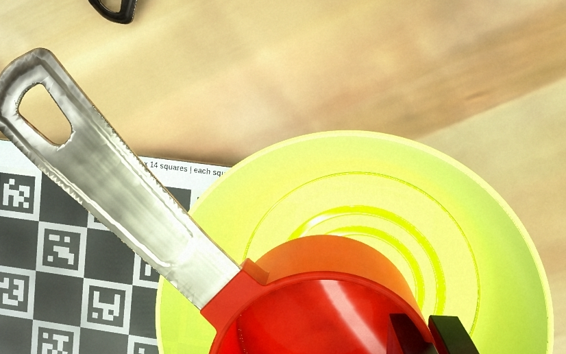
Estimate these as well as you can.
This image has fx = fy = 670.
Is it the red container at x=304, y=339 or point x=564, y=286 that's farther from the camera?
=> point x=564, y=286
Is point x=48, y=298 nearer than 500 millimetres to the camera or not? Return a boolean.
=> true
Please determine how far apart point x=564, y=286 and the red container at x=304, y=339 are. Spell it out.
=> one hundred thirteen millimetres
How far away from the viewer does point x=132, y=91 sit? Spell it out.
=> two hundred sixty-one millimetres
